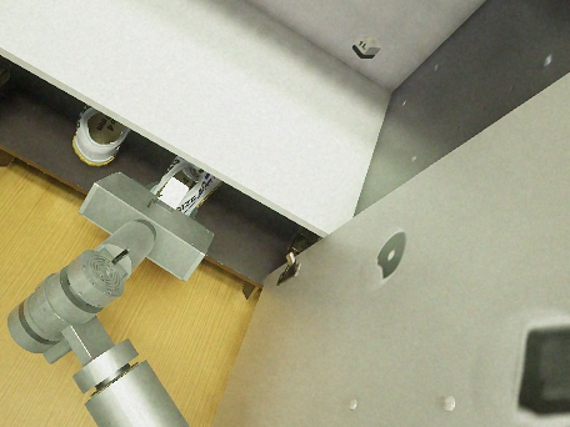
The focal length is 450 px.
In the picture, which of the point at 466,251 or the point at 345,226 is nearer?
the point at 466,251

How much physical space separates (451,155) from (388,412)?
0.209 m

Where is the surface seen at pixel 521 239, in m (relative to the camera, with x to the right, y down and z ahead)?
(0.131, 0.014, 0.263)

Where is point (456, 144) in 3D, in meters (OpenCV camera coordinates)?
(0.158, -0.064, 0.435)

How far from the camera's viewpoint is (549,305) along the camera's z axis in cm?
22.5

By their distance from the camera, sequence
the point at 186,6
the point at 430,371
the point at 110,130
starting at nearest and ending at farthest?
1. the point at 430,371
2. the point at 186,6
3. the point at 110,130

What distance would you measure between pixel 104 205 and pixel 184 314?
0.320 meters

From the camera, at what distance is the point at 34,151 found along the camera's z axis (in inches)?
24.73

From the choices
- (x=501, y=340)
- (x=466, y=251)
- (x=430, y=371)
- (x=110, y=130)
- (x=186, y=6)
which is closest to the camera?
(x=501, y=340)

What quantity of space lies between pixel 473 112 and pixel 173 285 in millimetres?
545

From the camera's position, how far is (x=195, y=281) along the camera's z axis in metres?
0.790

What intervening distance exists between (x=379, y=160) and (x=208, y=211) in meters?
0.280

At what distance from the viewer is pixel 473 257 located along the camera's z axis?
292 mm

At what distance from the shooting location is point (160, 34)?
0.559m

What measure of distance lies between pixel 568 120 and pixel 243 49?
16.99 inches

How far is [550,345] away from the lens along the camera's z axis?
0.702ft

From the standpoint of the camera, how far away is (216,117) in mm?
546

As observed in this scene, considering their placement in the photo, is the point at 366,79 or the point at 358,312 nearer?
the point at 358,312

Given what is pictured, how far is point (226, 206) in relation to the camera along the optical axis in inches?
28.77

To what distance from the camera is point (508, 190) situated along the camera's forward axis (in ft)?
0.969

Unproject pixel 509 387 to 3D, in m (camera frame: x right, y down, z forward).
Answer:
(0.105, 0.082, 0.221)

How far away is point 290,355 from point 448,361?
231mm

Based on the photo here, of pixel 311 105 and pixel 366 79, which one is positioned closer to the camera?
pixel 311 105
